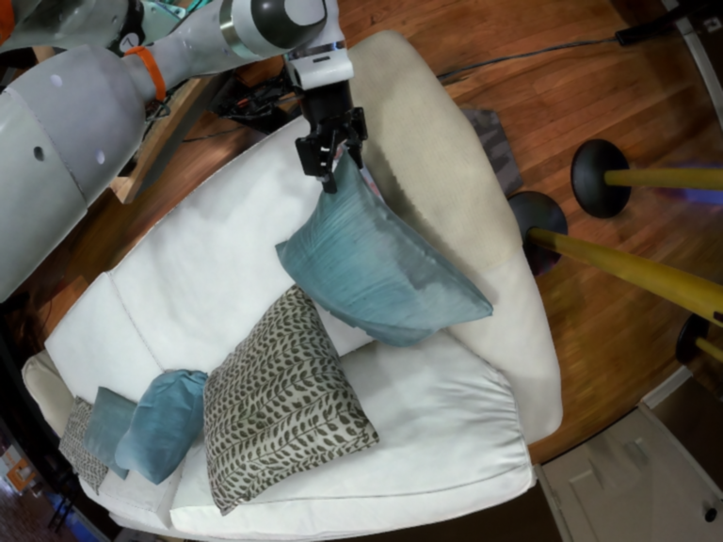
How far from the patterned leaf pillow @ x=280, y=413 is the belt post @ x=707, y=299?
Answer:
784 mm
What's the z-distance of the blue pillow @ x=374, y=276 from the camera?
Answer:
519 mm
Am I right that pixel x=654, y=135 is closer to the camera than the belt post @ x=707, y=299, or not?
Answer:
No
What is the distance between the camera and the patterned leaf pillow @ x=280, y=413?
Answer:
516 mm
